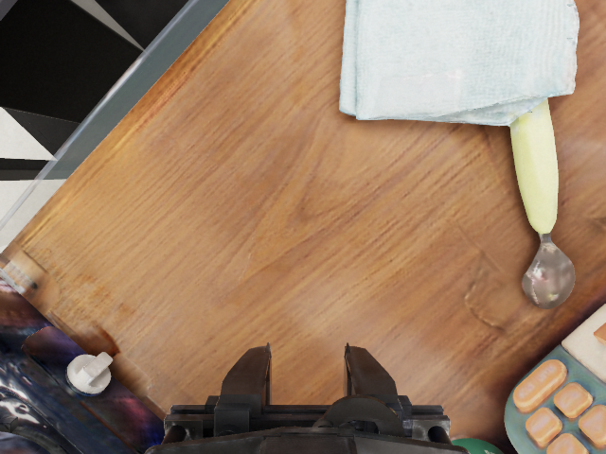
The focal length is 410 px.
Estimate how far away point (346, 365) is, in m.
0.167
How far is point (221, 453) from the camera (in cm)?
12.4
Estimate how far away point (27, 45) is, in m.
0.488
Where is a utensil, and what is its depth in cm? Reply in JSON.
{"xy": [531, 132], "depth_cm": 23.8}
